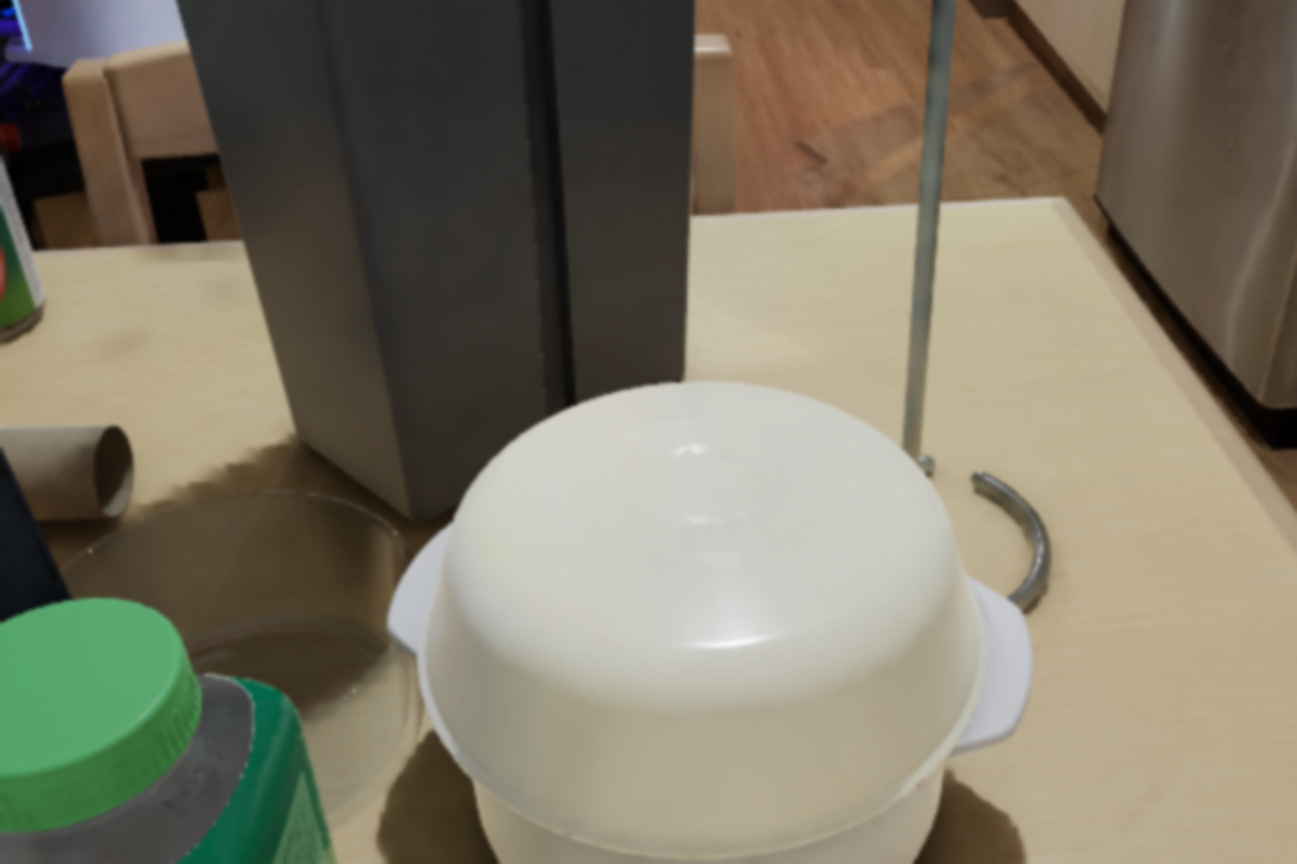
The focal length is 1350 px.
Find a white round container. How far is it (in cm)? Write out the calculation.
Location: (658, 590)
Opposite edges: (421, 621), (983, 621)
Size in pixels = 983 - 421 = 562 px
True size ≈ 18.9 cm
Distance from the camera = focal length · true size / size in pixels = 1350 · 18.9 / 562 = 45.4 cm
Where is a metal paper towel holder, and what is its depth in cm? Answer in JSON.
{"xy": [938, 101], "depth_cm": 50.4}
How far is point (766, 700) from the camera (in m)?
0.396
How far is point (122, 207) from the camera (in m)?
0.965
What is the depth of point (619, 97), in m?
0.645
